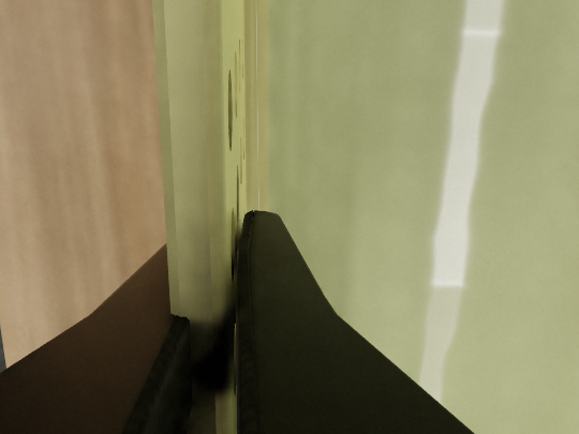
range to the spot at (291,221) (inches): 5
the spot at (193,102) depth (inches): 2
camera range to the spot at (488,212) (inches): 6
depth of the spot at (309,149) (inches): 5
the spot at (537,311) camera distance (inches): 6
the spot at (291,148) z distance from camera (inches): 5
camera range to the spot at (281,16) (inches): 5
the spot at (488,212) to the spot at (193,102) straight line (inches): 4
